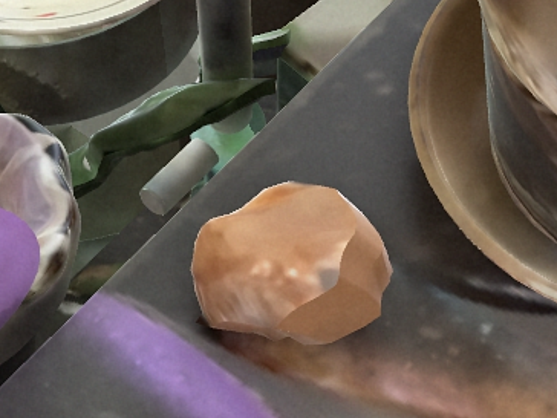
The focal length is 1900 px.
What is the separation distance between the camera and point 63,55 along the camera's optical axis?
1.10m

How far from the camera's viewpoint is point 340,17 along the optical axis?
100.1cm

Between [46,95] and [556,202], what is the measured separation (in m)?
0.45

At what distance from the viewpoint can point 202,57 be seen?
939 mm

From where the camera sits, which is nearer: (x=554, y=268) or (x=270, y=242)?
(x=270, y=242)

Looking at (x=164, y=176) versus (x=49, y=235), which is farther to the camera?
(x=164, y=176)

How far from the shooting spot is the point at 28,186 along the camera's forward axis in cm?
88.9

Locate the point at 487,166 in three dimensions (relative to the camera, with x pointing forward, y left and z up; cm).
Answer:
(80.6, -8.9, 1.8)

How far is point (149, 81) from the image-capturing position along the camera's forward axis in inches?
45.29

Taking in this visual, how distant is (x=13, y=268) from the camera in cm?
75.3

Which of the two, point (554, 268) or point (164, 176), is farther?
point (164, 176)

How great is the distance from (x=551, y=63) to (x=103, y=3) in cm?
46.9

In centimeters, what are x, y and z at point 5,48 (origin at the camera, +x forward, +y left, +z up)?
(108.5, 15.4, 9.1)

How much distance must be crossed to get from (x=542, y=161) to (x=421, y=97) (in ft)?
0.26

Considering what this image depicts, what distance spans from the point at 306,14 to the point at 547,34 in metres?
0.36

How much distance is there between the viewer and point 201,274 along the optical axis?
74.7cm

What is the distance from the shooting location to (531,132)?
2.368 ft
